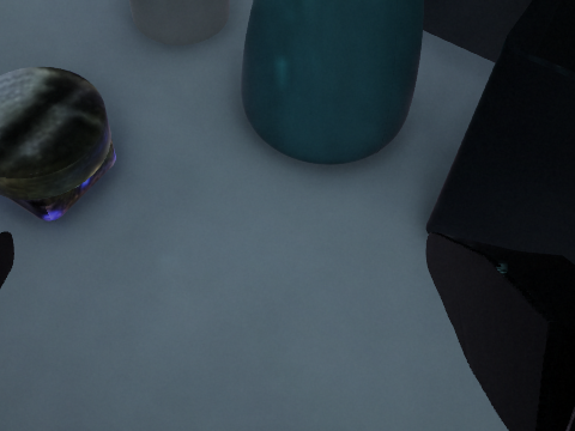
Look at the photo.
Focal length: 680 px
From where the picture was taken, the small jar at x=44, y=119 is about 0.281 meters away.
The real-world distance between the small jar at x=44, y=119 and pixel x=498, y=129 is approximately 0.179 meters.
Measured from the camera, pixel x=525, y=135 is 0.232 meters away.
The camera is separated from pixel x=65, y=181 by 0.276 meters.
